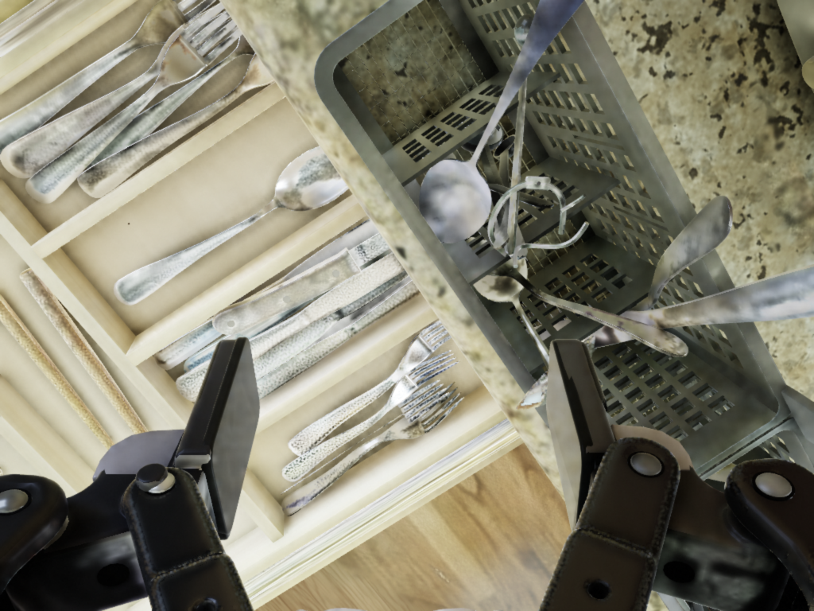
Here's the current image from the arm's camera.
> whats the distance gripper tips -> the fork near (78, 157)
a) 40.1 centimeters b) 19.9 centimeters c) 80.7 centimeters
a) 40.1 centimeters
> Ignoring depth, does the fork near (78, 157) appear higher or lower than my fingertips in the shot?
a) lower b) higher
b) higher
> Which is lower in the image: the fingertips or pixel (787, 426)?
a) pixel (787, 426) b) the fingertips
a) pixel (787, 426)
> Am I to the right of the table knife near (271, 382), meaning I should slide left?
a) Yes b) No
a) Yes
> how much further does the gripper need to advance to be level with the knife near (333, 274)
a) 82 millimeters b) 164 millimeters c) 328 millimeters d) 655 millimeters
c) 328 millimeters
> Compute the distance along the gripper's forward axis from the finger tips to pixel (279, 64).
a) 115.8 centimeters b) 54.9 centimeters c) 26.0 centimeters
c) 26.0 centimeters
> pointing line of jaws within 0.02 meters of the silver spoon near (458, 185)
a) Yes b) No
b) No
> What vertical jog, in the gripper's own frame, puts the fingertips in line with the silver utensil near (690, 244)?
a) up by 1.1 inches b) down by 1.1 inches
b) down by 1.1 inches
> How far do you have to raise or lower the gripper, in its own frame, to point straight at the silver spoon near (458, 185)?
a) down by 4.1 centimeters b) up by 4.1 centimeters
a) down by 4.1 centimeters
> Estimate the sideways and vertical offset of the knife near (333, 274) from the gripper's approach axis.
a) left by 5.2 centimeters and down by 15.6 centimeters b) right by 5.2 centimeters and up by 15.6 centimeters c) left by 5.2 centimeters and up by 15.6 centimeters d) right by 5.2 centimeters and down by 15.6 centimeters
a) left by 5.2 centimeters and down by 15.6 centimeters
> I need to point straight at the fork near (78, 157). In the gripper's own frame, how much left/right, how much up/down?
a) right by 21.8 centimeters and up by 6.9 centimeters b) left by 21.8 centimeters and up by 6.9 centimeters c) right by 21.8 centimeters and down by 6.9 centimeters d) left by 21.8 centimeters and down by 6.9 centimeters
d) left by 21.8 centimeters and down by 6.9 centimeters
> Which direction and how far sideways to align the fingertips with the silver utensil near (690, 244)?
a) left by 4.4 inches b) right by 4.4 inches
b) right by 4.4 inches
